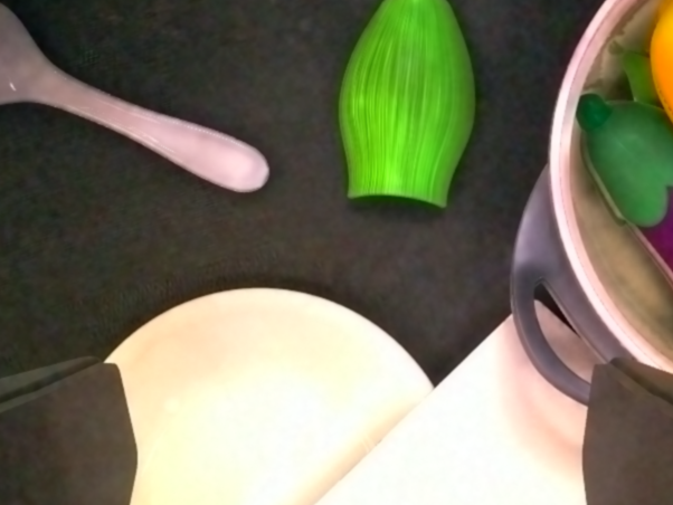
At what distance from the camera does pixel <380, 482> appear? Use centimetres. Maybe 32.1 centimetres.
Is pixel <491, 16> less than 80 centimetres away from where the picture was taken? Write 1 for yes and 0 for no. 1
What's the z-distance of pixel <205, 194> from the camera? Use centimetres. The camera is 34.1 centimetres from pixel <205, 194>.
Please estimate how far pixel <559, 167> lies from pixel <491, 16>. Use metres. Roughly 0.074 metres in a straight line.
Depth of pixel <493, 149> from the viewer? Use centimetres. About 33.5 centimetres from the camera.
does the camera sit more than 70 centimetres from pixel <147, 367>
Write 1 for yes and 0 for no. 0
